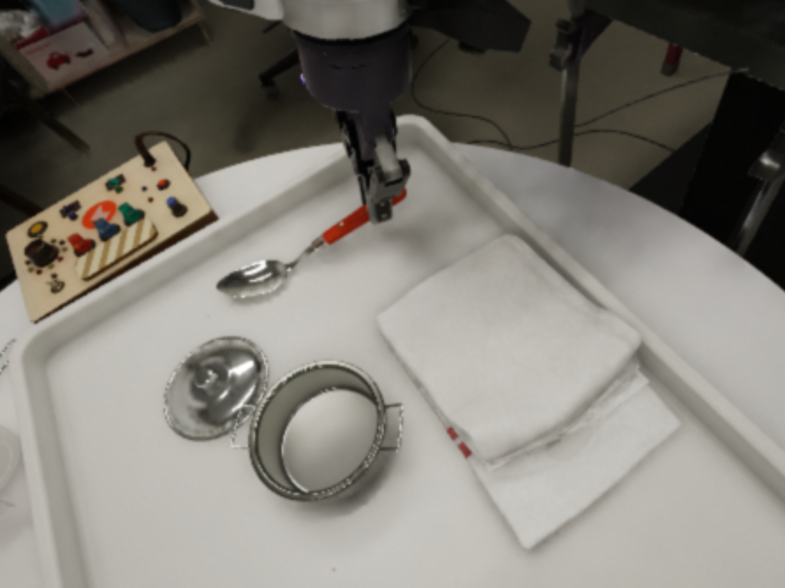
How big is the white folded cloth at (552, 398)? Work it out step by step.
Real span ≈ 20.3 cm
Opposite edges: (460, 260), (611, 487)
Span in the image = sqrt((611 - 460)^2 + (487 - 260)^2) = 273 px
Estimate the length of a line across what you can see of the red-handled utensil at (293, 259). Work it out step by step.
Real span ≈ 14.5 cm
Opposite edges: (227, 294), (369, 220)
Span in the image = sqrt((369 - 227)^2 + (294 - 220)^2) = 160 px
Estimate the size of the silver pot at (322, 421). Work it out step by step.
Real span ≈ 9.7 cm
Opposite edges: (262, 480), (375, 384)
Span in the image = sqrt((375 - 262)^2 + (480 - 384)^2) = 148 px
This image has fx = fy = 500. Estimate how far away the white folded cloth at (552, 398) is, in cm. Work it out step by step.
Distance = focal length * real span / span in the image = 500 * 20.3 / 273 = 37.2 cm
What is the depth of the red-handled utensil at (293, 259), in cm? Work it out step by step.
Distance = focal length * real span / span in the image = 500 * 14.5 / 160 = 45.3 cm
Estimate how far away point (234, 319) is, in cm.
45.7
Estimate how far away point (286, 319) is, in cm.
44.7
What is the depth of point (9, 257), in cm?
168.8
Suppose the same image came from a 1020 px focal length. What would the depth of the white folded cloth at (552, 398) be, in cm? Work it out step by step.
Distance = focal length * real span / span in the image = 1020 * 20.3 / 273 = 75.8 cm
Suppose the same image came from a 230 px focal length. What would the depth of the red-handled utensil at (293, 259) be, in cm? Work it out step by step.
Distance = focal length * real span / span in the image = 230 * 14.5 / 160 = 20.8 cm
